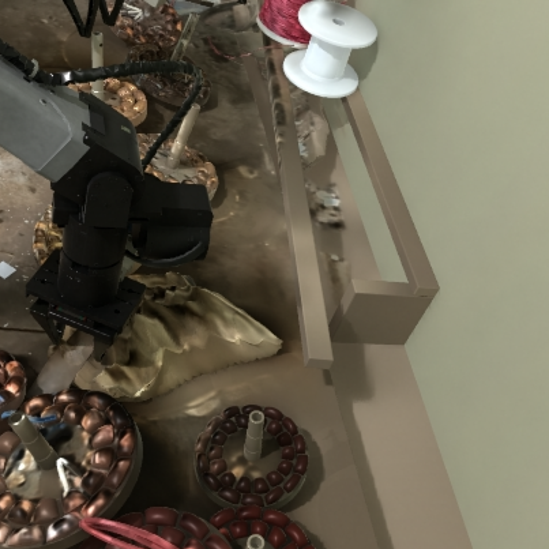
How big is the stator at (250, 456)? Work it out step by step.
Real size ≈ 11.7 cm
Endpoints: (194, 455), (309, 458)
Size in the image = √((309 − 194)² + (458 − 455)²) = 115 px
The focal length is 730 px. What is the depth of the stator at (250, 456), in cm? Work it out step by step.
Distance from the camera = focal length × real size / size in the image = 730 × 11.7 / 115 = 74.3 cm
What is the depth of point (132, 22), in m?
1.25
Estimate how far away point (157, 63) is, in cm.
56.3
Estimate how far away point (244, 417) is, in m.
0.77
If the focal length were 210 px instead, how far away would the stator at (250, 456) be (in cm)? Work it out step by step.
Distance from the camera = focal length × real size / size in the image = 210 × 11.7 / 115 = 21.4 cm
